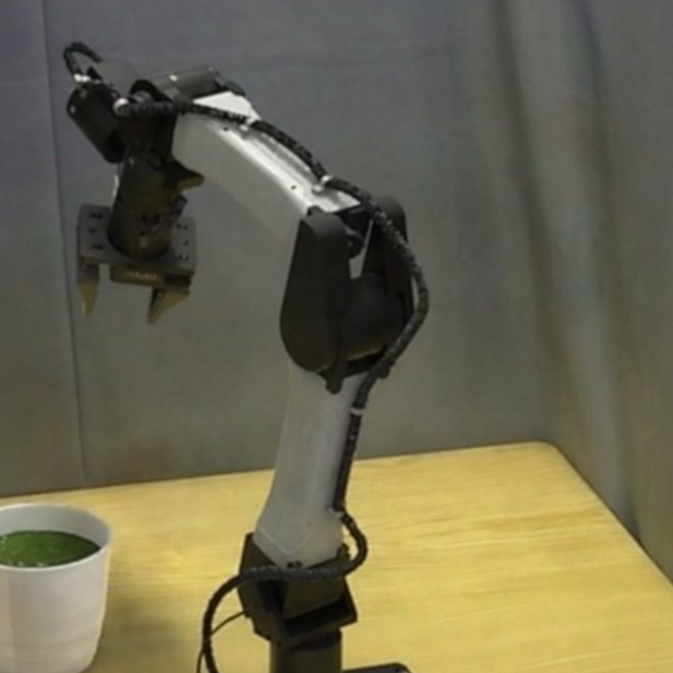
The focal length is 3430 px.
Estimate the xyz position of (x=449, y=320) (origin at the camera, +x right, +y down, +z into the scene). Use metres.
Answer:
(0.111, -0.016, 3.368)

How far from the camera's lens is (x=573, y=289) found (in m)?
3.290

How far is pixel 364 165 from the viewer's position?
3290 millimetres

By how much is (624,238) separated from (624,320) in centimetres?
8.0

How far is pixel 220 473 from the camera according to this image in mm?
3364

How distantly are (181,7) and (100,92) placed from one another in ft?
1.015

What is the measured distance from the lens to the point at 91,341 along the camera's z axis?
3.272 metres

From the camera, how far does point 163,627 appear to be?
3056mm

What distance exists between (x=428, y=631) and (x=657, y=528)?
257 millimetres

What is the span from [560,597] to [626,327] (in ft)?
0.856

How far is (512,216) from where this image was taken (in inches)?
130.76

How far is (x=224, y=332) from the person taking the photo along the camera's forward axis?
3313 mm

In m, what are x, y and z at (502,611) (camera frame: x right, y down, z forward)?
(0.149, 0.247, 3.097)

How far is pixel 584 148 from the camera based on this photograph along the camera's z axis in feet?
10.541
